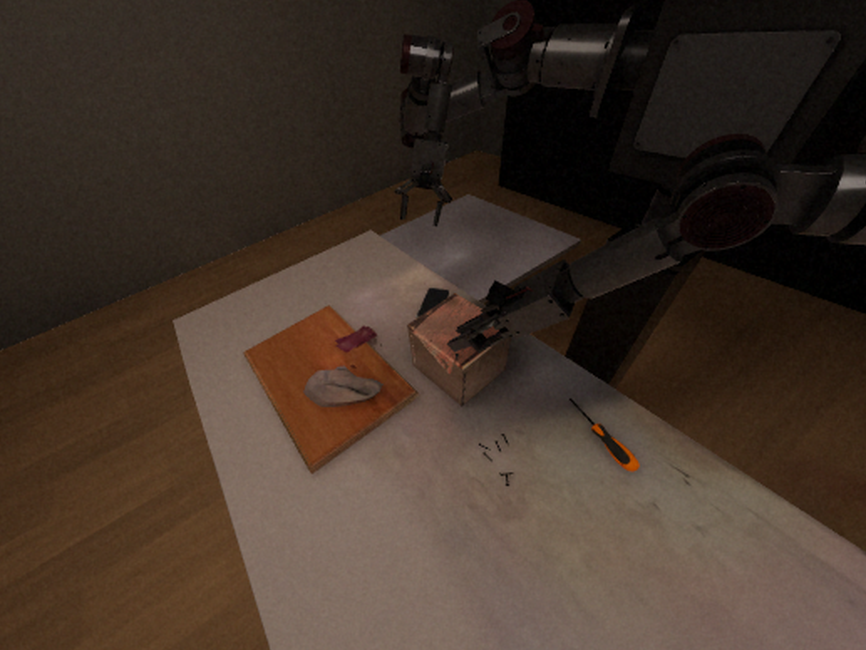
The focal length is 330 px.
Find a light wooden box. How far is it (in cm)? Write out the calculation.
Position in the image: (491, 367)
Edge pixels: (413, 366), (502, 372)
Apparent size = sqrt((502 - 413)^2 + (372 - 366)^2) = 89 px
Real size: about 20.9 cm
Depth = focal length * real size / apparent size = 330 * 20.9 / 89 = 77.5 cm
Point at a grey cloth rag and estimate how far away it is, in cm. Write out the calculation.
Position in the image: (335, 386)
Edge pixels: (305, 393), (373, 380)
Apparent size = sqrt((373 - 305)^2 + (393 - 380)^2) = 69 px
Real size: about 16.7 cm
Depth = focal length * real size / apparent size = 330 * 16.7 / 69 = 79.9 cm
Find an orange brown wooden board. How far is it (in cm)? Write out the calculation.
Position in the image: (293, 355)
Edge pixels: (276, 413), (380, 354)
Apparent size = sqrt((380 - 276)^2 + (413 - 354)^2) = 120 px
Real size: about 28.9 cm
Depth = focal length * real size / apparent size = 330 * 28.9 / 120 = 79.5 cm
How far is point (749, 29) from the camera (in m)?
0.485
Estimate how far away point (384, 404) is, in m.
0.739
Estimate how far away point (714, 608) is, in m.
0.463
